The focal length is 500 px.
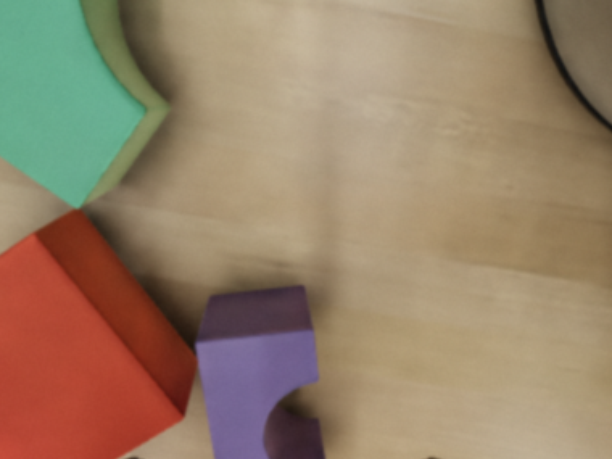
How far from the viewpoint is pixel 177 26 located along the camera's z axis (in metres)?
0.161

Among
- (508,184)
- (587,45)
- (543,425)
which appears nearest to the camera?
(587,45)

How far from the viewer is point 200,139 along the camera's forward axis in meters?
0.170

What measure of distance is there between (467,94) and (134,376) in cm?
14.2

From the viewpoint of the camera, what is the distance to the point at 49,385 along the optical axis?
0.494 feet

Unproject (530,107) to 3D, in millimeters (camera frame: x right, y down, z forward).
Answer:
(77, -42, 176)

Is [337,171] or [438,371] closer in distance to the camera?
[337,171]

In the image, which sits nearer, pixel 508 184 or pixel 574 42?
pixel 574 42

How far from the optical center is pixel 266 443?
0.165m

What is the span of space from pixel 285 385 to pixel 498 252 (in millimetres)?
93

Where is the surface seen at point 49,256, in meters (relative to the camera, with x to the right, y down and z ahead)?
(-0.074, 0.008, 0.140)

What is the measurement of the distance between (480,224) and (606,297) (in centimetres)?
5.8

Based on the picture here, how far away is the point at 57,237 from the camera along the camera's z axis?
148 millimetres

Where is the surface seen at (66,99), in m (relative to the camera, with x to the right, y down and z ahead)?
(-0.063, -0.034, 0.129)

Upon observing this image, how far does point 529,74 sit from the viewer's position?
0.174 metres

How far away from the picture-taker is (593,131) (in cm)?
18.0

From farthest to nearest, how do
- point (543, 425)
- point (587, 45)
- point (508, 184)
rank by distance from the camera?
point (543, 425)
point (508, 184)
point (587, 45)

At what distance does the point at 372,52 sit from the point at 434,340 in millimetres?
109

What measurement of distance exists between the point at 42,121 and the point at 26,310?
0.056m

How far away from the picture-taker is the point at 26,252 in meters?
0.139

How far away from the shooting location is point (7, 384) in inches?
5.88

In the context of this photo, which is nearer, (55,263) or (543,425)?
(55,263)

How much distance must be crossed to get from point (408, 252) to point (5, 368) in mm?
138
